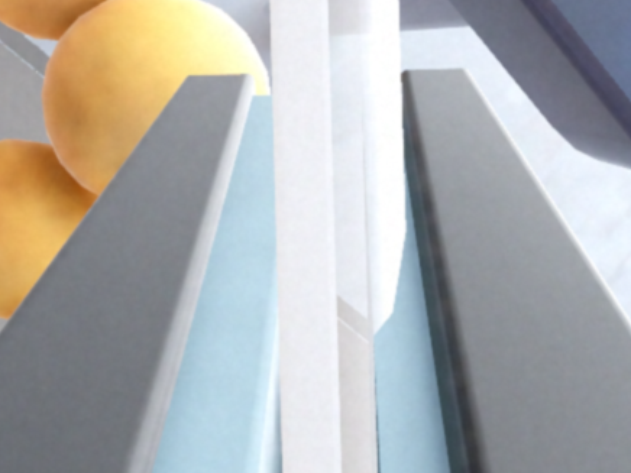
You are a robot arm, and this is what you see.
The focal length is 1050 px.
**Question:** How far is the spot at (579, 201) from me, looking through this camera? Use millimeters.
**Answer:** 1030 millimeters

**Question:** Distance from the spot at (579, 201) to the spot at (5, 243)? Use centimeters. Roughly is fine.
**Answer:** 97 centimeters

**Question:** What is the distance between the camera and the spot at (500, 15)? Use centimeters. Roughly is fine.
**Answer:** 28 centimeters

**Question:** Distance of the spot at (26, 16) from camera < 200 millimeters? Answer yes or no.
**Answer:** Yes

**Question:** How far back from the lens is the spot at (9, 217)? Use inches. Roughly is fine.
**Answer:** 4 inches

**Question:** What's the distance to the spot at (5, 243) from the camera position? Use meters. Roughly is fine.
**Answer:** 0.11 meters

